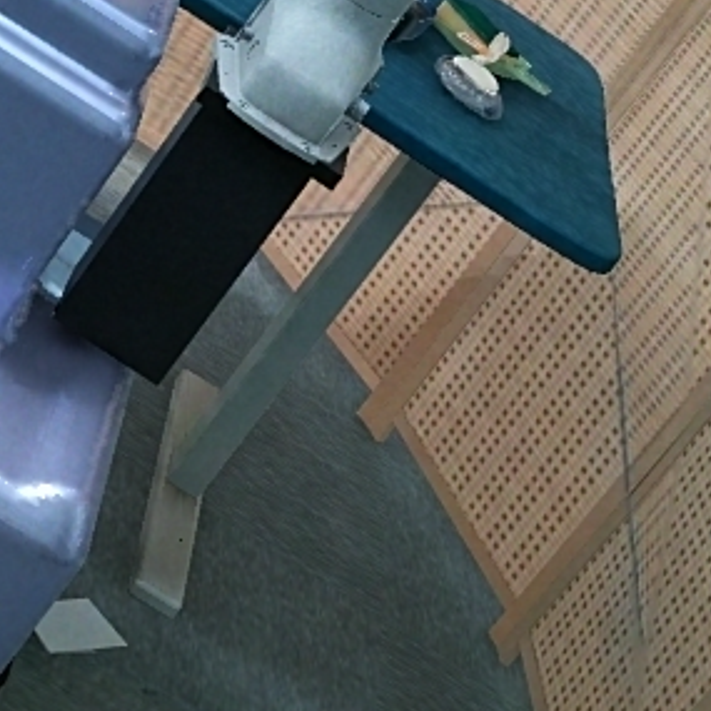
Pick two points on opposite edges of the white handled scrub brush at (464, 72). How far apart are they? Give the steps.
True span ≈ 7.0 cm
Opposite edges: (436, 71), (493, 75)
Apparent span = √((493 - 436)² + (75 - 71)²) = 57 px
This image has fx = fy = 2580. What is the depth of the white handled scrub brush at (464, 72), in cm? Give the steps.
Depth = focal length · true span / apparent span = 2580 · 7.0 / 57 = 316.8 cm
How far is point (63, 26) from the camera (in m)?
2.63
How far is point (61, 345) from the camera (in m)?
2.83
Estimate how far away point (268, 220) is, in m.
2.75
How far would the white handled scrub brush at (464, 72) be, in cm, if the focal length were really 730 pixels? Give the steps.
Depth = focal length · true span / apparent span = 730 · 7.0 / 57 = 89.6 cm
